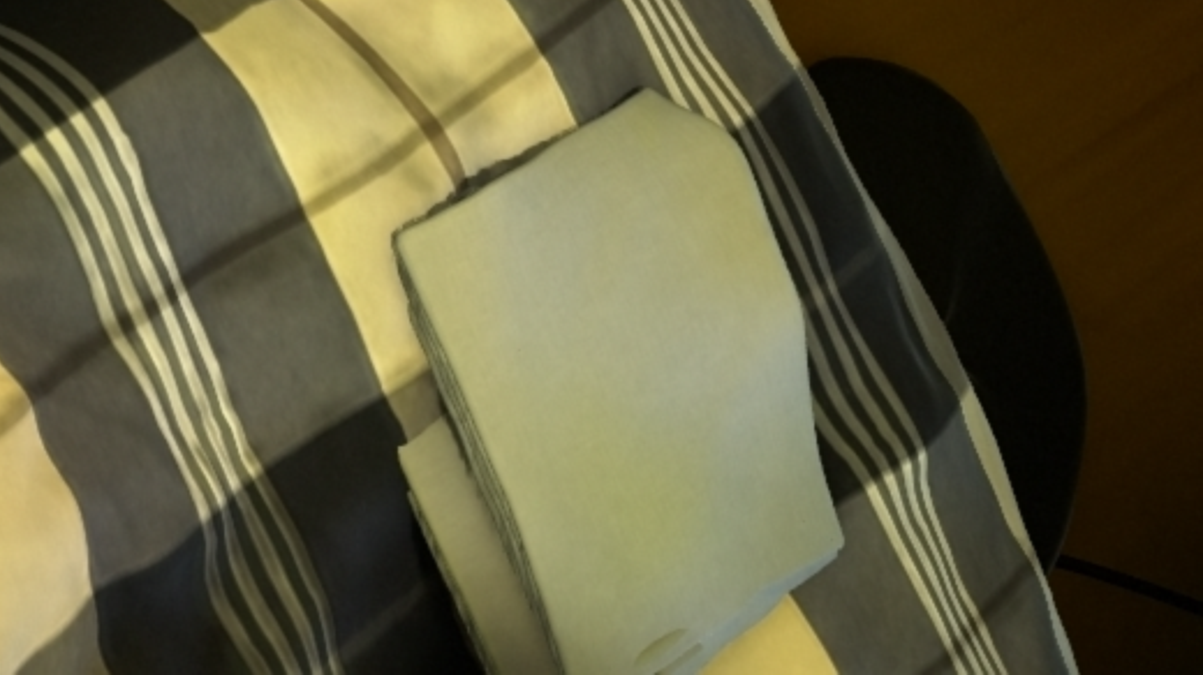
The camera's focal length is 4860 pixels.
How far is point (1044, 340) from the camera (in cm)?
298.7
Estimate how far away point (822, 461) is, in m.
1.92
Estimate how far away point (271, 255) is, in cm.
174.9
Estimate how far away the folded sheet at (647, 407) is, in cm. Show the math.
Physical size ≈ 20.3 cm
Edge pixels: (541, 150), (741, 635)
Size in the image = √((741 - 541)² + (635 - 150)²) = 525 px
Distance from the camera = focal length · physical size / size in the image = 4860 · 20.3 / 525 = 187.9 cm
